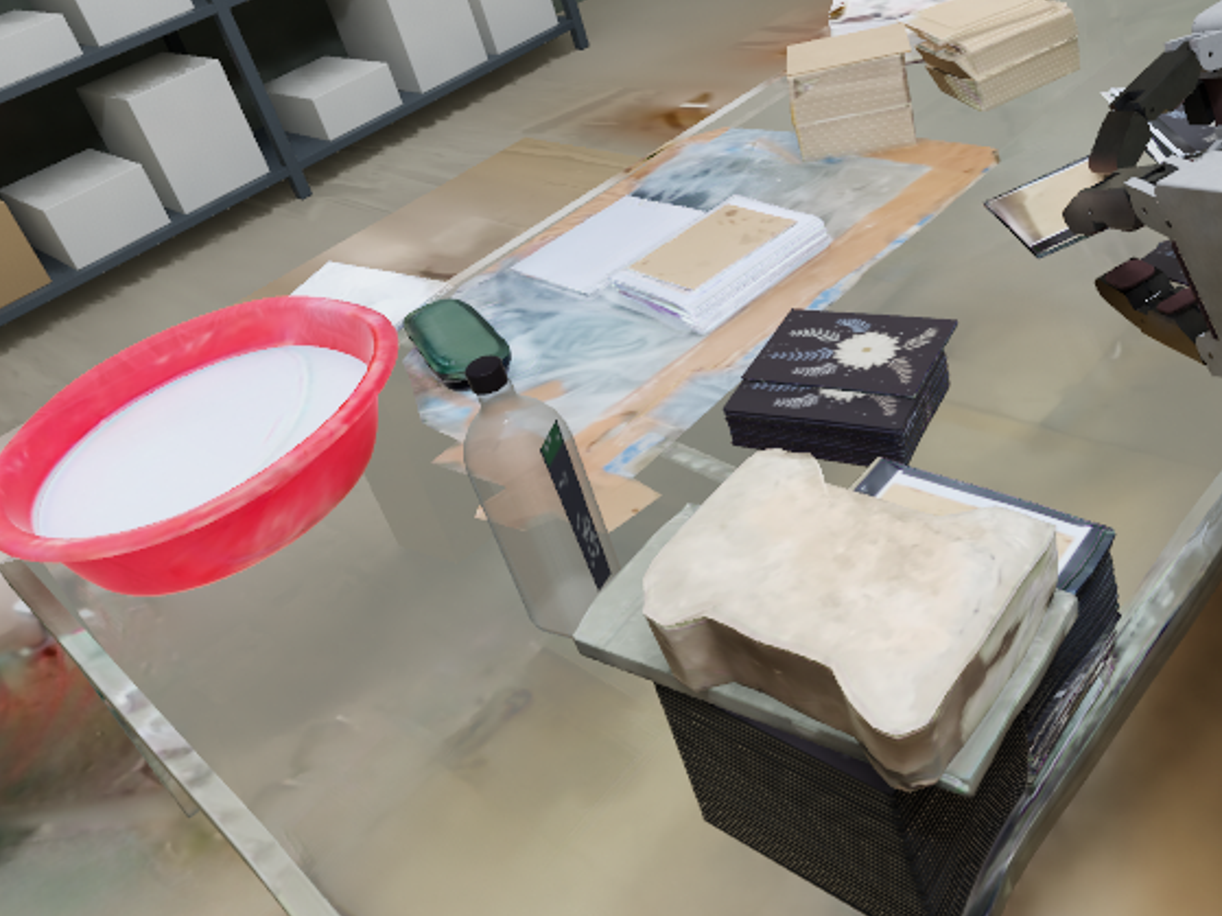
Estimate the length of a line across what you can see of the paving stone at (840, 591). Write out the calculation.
Real size ≈ 19.7 cm
Opposite edges: (689, 518), (1011, 674)
Size in the image = sqrt((1011 - 689)^2 + (674 - 518)^2) = 358 px
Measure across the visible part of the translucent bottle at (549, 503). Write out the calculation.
Real size ≈ 8.2 cm
Opposite edges: (491, 529), (592, 486)
Size in the image = sqrt((592 - 491)^2 + (529 - 486)^2) = 110 px
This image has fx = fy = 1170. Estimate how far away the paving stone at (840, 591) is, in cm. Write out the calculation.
Distance = focal length * real size / size in the image = 1170 * 19.7 / 358 = 64.4 cm
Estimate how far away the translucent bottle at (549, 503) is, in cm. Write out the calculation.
Distance = focal length * real size / size in the image = 1170 * 8.2 / 110 = 87.2 cm
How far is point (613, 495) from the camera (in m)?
1.081
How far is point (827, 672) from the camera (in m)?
0.580
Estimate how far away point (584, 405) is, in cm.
122.0
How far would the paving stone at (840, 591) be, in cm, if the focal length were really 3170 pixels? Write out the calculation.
Distance = focal length * real size / size in the image = 3170 * 19.7 / 358 = 174.4 cm
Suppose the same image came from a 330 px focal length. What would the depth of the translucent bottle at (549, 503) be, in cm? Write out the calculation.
Distance = focal length * real size / size in the image = 330 * 8.2 / 110 = 24.6 cm
